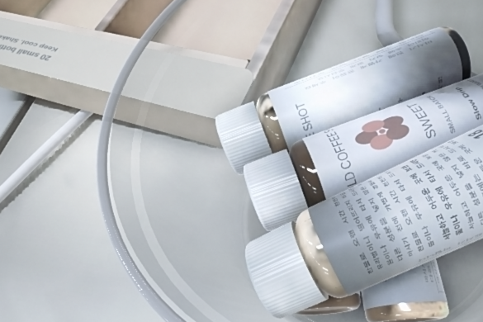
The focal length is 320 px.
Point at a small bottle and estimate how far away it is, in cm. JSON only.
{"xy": [421, 229], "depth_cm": 6.6}
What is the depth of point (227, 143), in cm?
9.6
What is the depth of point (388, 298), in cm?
8.7
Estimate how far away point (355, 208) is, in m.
0.070
